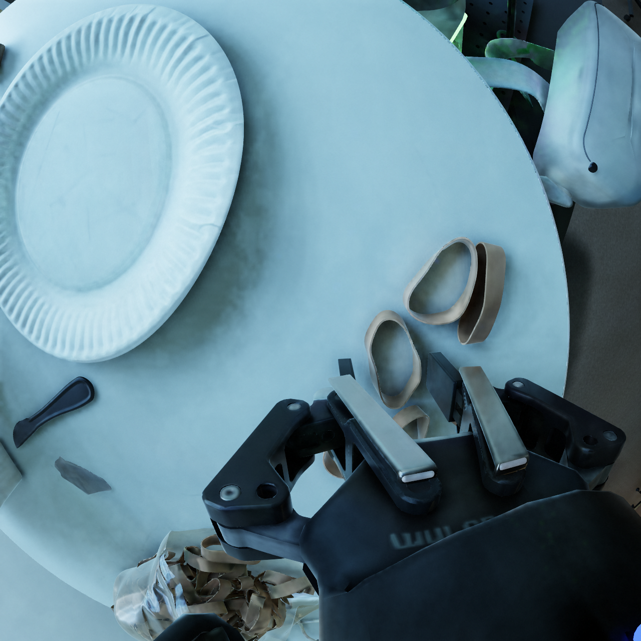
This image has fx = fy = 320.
1. Say the move that gets the fingers lined up with pixel x=299, y=48. In cm, please. Roughly is fine. Just the number. Use signs: + is right and up.
[-5, +18]
2. What side-to-side motion aligns the claw with pixel x=350, y=196 in cm? Roughly is fine. Just the number. Use signs: + is right.
-2
3. camera view, up or down, to get the fingers pointed at the black plastic knife at x=73, y=397
down
4. How far sideways, vertically and forward or back is pixel x=63, y=386 from the tool tip in cm? Roughly is fine. Just the number. Use signs: + is right and up and forward.
[-23, -3, +1]
